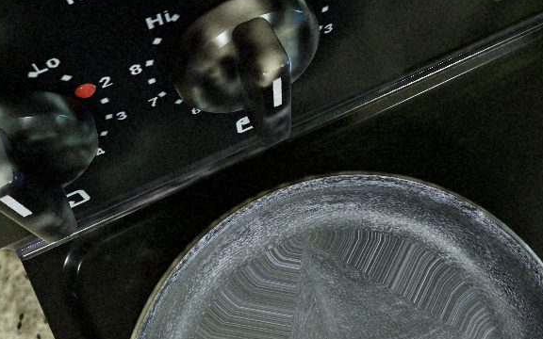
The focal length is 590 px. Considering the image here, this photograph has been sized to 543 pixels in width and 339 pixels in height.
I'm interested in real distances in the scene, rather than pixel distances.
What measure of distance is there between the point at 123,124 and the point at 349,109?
0.762ft

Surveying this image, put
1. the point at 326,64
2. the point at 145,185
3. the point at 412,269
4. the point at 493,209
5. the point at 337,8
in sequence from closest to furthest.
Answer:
the point at 337,8 → the point at 326,64 → the point at 145,185 → the point at 412,269 → the point at 493,209

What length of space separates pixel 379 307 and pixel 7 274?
262 mm

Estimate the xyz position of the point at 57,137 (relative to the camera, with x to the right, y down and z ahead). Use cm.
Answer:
(-5.7, -0.8, 15.8)

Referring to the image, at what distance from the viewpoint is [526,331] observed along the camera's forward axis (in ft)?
1.232

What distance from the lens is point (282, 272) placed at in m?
0.374

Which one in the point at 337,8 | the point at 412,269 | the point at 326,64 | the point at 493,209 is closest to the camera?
the point at 337,8

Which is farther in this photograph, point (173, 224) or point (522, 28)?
point (522, 28)

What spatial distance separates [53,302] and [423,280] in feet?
0.767

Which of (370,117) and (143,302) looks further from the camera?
(370,117)

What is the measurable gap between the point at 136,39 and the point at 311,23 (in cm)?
4.9

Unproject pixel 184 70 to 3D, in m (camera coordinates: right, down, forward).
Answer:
(-0.024, -0.027, 0.162)

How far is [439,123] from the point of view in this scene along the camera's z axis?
1.353 ft

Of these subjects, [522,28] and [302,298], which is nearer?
[302,298]

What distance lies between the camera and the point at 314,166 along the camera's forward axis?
1.313 feet

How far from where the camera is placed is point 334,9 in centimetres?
18.6

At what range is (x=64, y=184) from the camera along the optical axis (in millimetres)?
181

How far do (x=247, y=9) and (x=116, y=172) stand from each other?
89 mm

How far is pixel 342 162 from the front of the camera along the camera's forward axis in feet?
1.319

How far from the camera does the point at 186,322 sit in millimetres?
363

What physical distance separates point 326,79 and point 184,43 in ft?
0.262

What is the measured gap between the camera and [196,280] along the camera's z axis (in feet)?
1.187

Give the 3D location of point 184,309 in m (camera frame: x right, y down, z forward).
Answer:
(-0.053, 0.085, 0.361)
